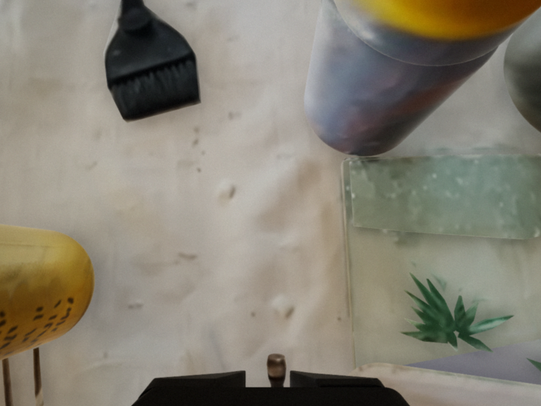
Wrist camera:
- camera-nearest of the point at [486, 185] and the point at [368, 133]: The point at [368, 133]
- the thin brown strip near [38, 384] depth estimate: 16.5 centimetres
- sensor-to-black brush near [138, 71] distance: 18.8 centimetres
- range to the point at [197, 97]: 18.6 centimetres
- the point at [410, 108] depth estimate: 12.5 centimetres
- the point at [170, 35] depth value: 19.3 centimetres
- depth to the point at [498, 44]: 9.6 centimetres
